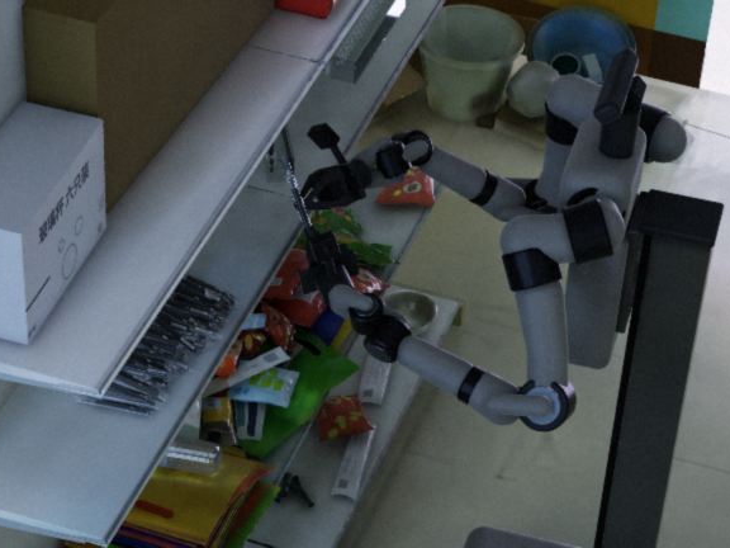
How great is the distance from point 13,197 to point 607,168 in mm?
1006

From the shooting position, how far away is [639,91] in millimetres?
3566

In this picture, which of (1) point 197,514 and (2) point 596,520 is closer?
(1) point 197,514

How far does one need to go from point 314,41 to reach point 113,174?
584mm

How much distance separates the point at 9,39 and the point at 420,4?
146.7 centimetres

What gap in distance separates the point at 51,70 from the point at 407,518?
6.017 ft

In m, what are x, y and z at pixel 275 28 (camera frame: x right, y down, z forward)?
(-0.156, -0.427, 3.890)

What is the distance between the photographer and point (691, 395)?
5190 millimetres

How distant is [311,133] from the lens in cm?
383.5

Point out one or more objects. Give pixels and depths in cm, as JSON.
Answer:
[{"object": "white carton", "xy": [36, 215], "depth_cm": 311.5}]

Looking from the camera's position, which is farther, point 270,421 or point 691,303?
point 270,421

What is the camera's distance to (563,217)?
3561mm

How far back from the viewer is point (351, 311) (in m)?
3.684

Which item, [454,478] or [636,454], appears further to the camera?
[454,478]

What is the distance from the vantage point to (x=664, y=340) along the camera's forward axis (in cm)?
380.4

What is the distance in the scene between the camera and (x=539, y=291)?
355.3cm

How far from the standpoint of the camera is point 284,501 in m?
4.681

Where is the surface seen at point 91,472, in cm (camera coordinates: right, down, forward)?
(-42.0, 30.5, 343.5)
